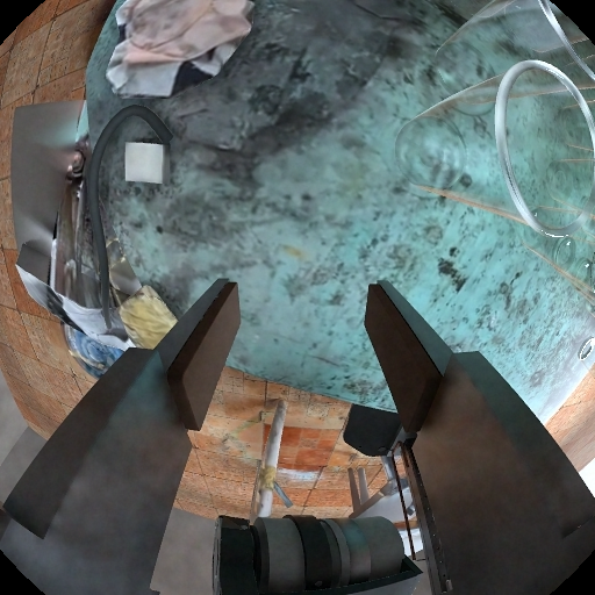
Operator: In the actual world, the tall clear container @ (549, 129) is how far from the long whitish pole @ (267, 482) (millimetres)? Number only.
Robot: 984
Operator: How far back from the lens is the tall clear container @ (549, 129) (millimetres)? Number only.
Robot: 78
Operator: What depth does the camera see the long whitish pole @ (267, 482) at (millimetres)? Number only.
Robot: 732
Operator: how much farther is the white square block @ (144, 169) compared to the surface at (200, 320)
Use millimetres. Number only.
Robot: 119
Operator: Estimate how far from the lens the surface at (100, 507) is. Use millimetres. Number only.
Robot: 18
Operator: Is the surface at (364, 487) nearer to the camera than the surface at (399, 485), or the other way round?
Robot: surface at (399, 485)
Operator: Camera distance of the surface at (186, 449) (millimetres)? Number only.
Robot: 45
